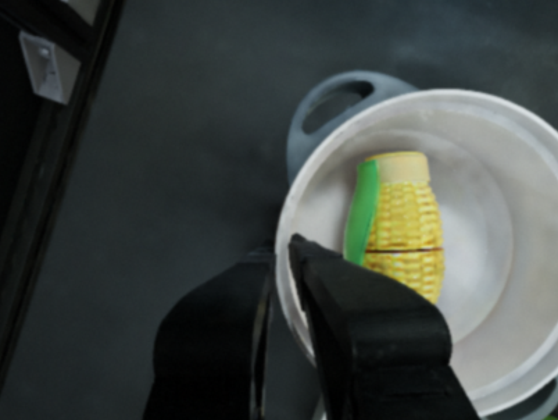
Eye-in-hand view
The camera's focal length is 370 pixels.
Query: Hey, is the yellow toy corn @ (x=415, y=202) within 40 mm of your fingertips right now? Write 1 for yes and 0 for no.
Result: 0
